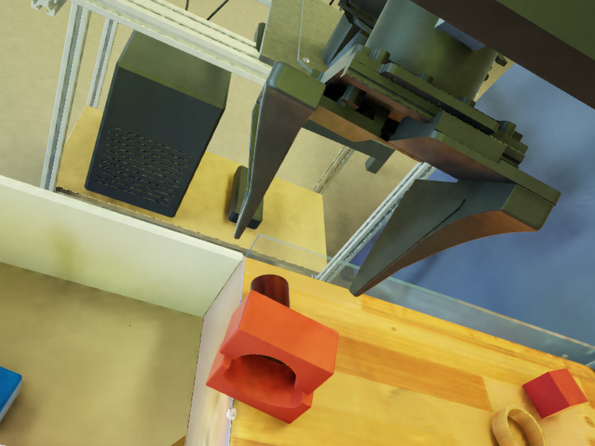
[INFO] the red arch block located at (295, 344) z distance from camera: 271 mm
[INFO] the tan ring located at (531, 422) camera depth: 396 mm
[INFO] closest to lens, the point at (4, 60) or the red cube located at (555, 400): the red cube located at (555, 400)
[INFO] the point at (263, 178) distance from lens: 233 mm
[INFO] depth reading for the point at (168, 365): 388 mm
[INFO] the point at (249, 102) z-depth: 1565 mm
